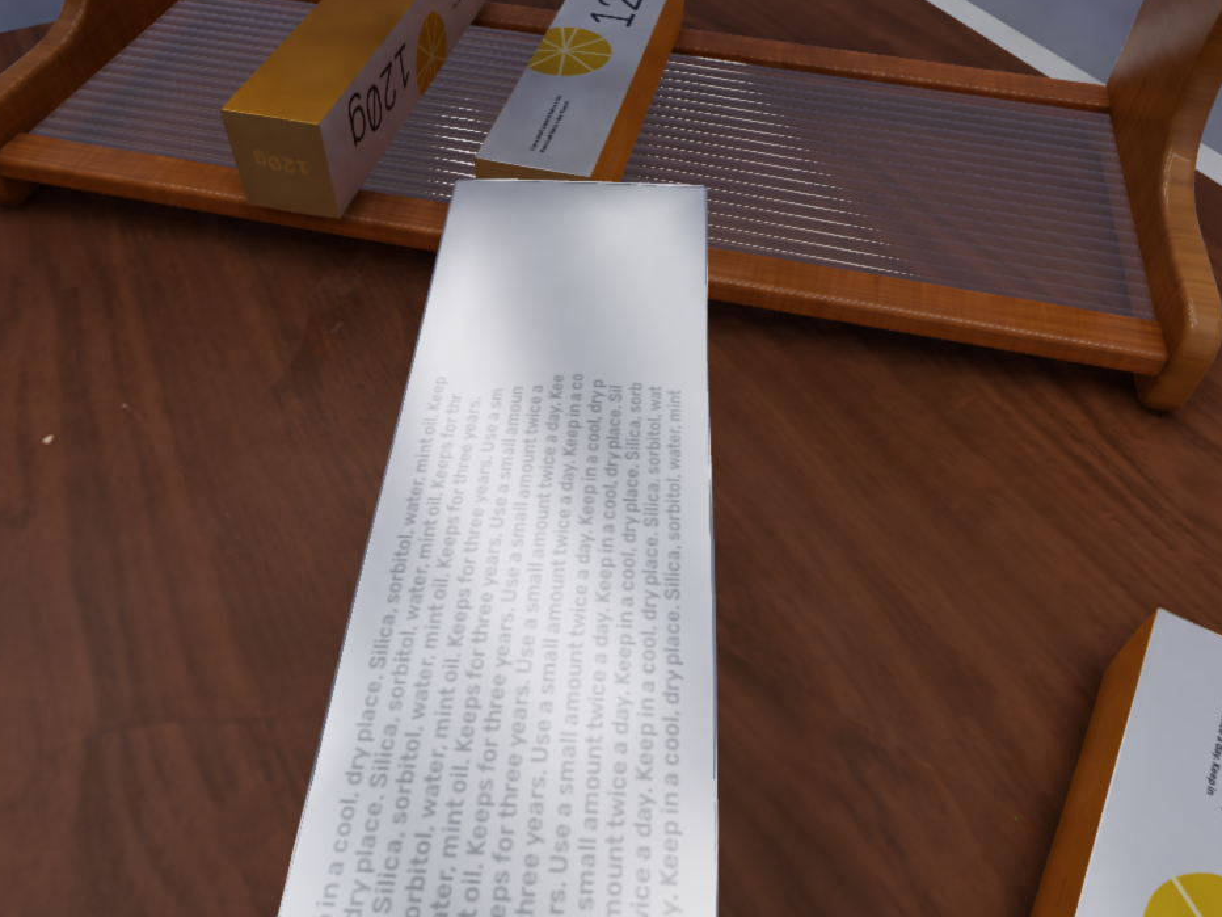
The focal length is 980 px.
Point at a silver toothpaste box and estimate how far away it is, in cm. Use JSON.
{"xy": [492, 756], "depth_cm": 10.2}
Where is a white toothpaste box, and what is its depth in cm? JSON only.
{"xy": [623, 20], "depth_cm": 41.8}
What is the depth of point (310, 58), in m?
0.378
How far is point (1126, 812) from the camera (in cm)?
22.4
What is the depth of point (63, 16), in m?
0.443
